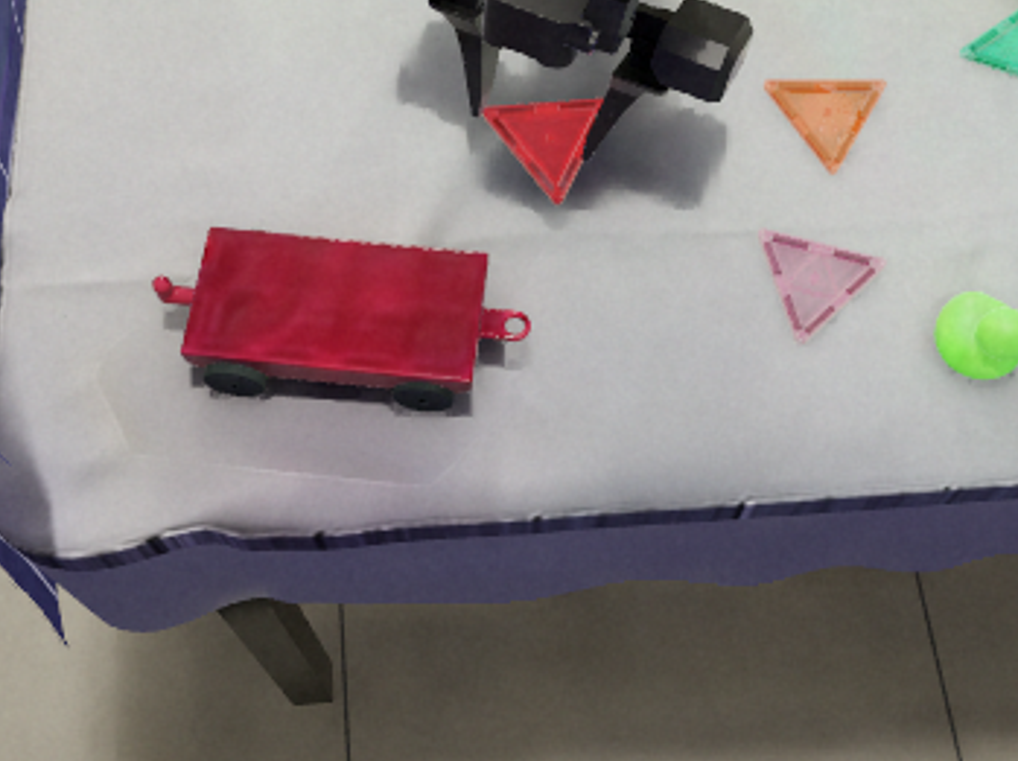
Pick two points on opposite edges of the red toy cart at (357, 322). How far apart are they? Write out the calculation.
Real span ≈ 17.5 cm
Endpoints: (190, 307), (522, 338)
Span in the image = √((522 - 190)² + (338 - 307)²) = 333 px
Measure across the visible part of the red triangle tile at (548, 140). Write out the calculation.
Real span ≈ 5.6 cm
Endpoints: (487, 121), (583, 152)
Span in the image = √((583 - 487)² + (152 - 121)²) = 101 px
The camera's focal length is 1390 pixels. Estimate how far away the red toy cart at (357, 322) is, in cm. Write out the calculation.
Distance from the camera = focal length · real span / span in the image = 1390 · 17.5 / 333 = 73.0 cm
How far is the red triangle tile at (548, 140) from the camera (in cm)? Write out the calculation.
Distance from the camera = focal length · real span / span in the image = 1390 · 5.6 / 101 = 77.1 cm
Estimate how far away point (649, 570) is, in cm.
84.7
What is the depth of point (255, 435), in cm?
73.9
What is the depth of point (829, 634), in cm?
142.2
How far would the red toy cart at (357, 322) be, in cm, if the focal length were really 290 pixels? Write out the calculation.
Distance from the camera = focal length · real span / span in the image = 290 · 17.5 / 333 = 15.2 cm
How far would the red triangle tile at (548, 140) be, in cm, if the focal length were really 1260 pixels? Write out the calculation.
Distance from the camera = focal length · real span / span in the image = 1260 · 5.6 / 101 = 69.9 cm
